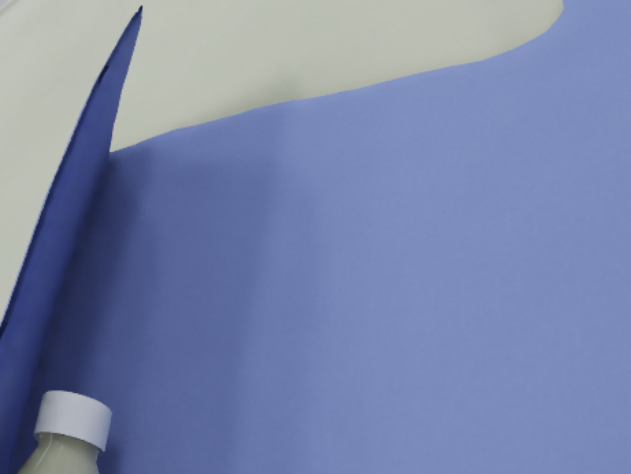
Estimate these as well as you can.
the depth at pixel 613,147? Use centimeters. Digits only. -> 29.3
How far back from the lens is pixel 160,258? Use centimeters. Digits only. -> 40.2
Which one's further back, pixel 420,306 or pixel 616,413? -> pixel 420,306
Depth reading at pixel 167,263? Use centimeters. Digits only. -> 39.6
What's the camera depth reading for pixel 192,222? Use centimeters. Digits only. -> 40.6
How far is pixel 66,387 from where the picture was taken? Use centimeters. Digits only. -> 38.2
